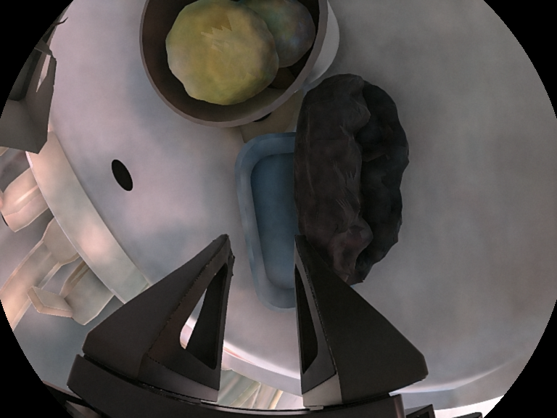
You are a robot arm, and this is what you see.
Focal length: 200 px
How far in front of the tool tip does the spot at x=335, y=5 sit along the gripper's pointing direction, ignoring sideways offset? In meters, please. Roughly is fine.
0.06 m
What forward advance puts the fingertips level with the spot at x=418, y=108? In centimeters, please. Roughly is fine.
4 cm
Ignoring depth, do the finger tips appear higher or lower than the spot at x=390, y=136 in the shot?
lower
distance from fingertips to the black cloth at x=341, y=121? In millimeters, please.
66 mm
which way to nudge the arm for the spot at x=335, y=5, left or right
right
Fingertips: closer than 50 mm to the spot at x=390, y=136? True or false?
false
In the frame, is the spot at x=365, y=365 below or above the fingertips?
below
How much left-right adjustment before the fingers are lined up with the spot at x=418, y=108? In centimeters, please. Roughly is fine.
9 cm to the right
